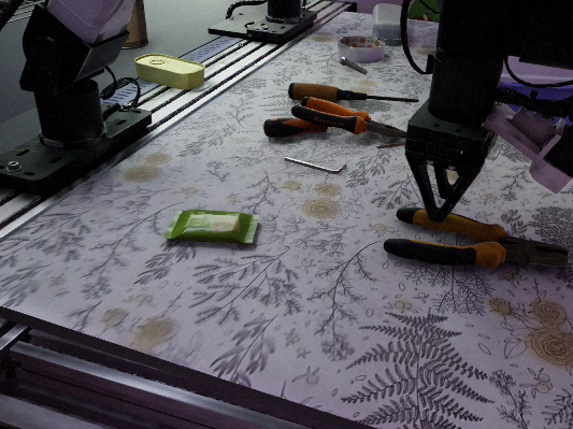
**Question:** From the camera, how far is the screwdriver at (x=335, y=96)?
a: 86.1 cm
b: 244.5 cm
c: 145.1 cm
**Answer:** a

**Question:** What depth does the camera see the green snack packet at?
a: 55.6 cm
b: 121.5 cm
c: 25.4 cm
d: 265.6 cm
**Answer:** a

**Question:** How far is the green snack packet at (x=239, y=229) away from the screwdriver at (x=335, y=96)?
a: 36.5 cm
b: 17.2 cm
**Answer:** a

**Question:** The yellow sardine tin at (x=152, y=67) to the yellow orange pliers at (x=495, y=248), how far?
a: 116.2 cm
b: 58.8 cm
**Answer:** b

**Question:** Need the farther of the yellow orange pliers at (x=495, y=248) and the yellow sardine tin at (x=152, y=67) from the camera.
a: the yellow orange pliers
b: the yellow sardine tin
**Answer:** b

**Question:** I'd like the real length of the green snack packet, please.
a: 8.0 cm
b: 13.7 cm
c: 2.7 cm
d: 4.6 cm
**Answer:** a

